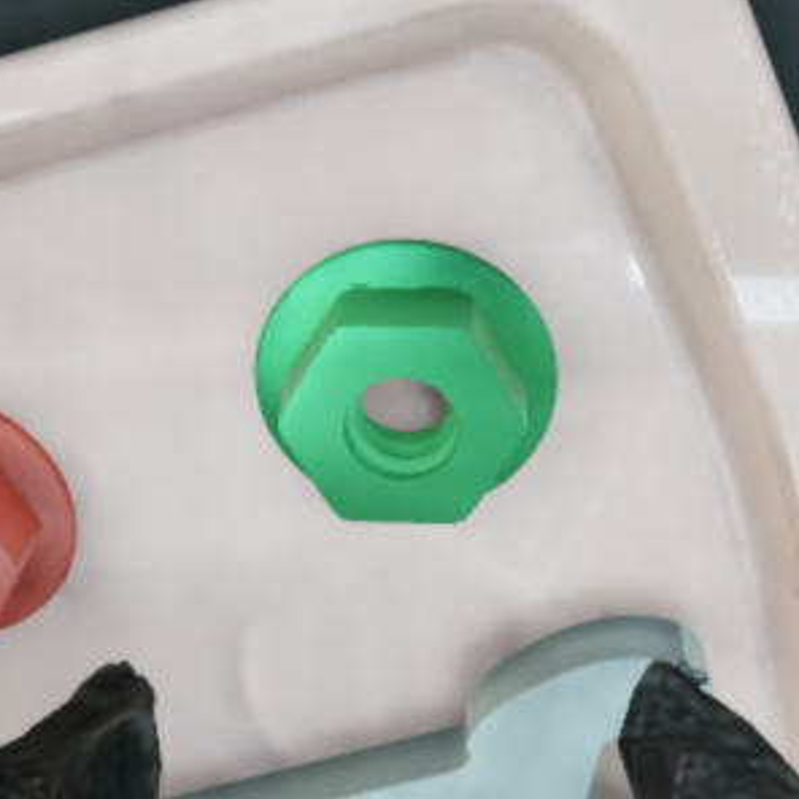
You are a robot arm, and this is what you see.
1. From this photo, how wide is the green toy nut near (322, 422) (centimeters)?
Approximately 3.1 cm.
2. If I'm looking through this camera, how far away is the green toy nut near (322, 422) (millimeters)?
The green toy nut near (322, 422) sits about 166 mm away.
